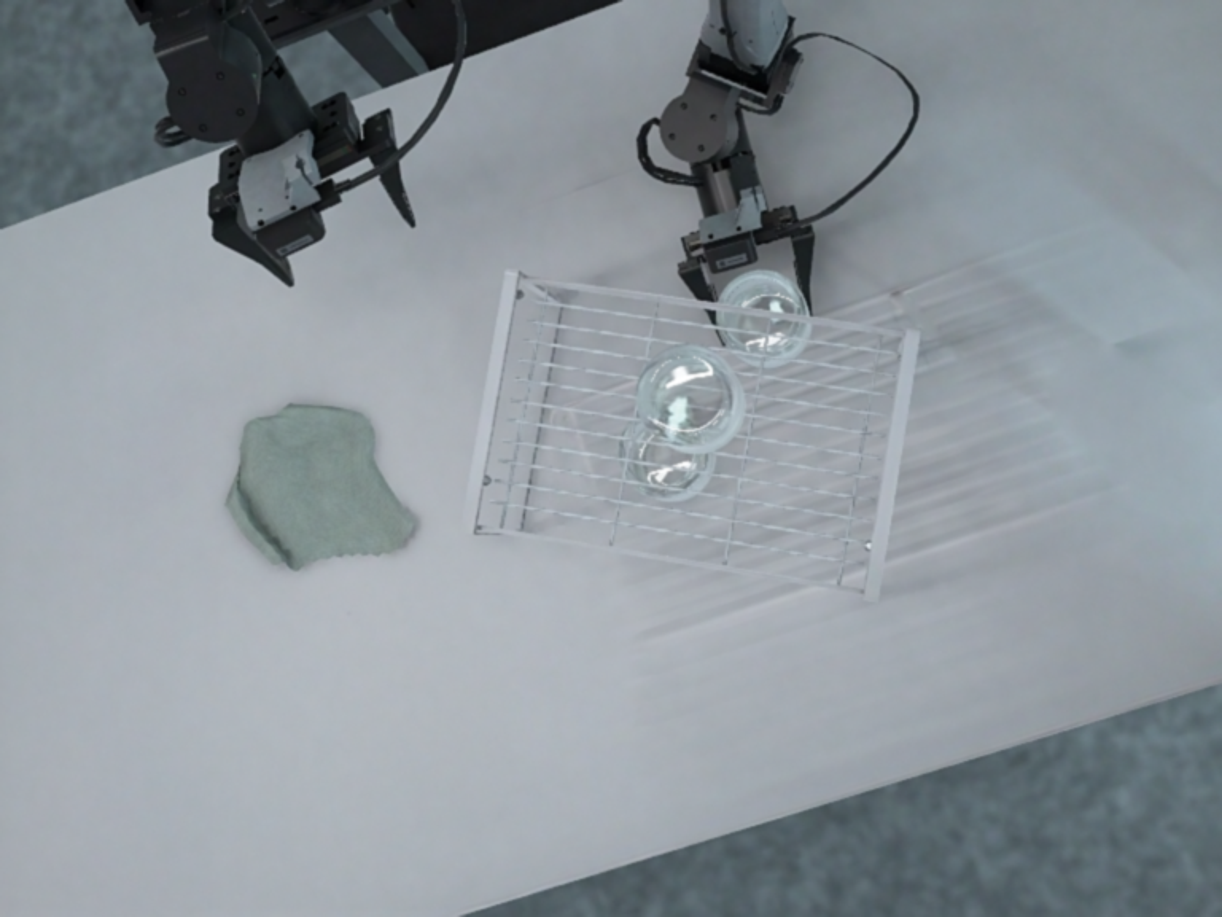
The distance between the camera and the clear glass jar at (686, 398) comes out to 1.28 m.
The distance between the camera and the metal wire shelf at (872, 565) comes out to 1.33 m.
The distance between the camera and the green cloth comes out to 1.58 m.
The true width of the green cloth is 0.14 m.
